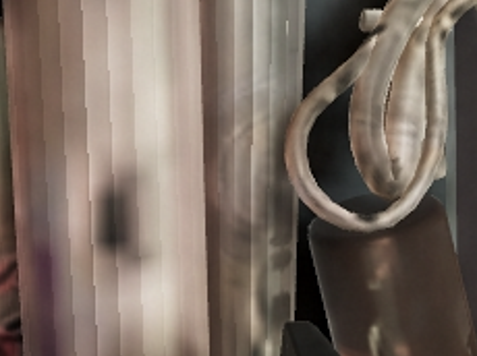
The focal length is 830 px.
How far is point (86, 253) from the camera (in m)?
0.092
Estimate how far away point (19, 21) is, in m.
0.092
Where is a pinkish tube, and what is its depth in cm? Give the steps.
Position in the image: (129, 313)
Endpoints: (12, 180), (203, 174)
Size in the image = √((203 - 12)² + (180 - 174)²) = 191 px
Actual size ≈ 2.2 cm
Distance from the camera = focal length · actual size / size in the image = 830 · 2.2 / 191 = 9.6 cm
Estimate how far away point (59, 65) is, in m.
0.090
